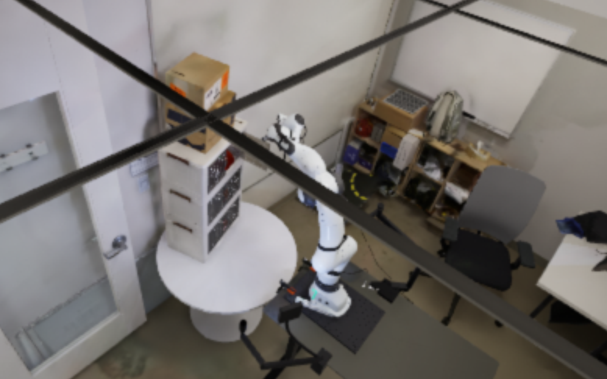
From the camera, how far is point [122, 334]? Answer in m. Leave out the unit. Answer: 2.88
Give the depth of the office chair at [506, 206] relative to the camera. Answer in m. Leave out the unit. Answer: 3.26
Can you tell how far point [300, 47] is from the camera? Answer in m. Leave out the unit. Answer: 2.95
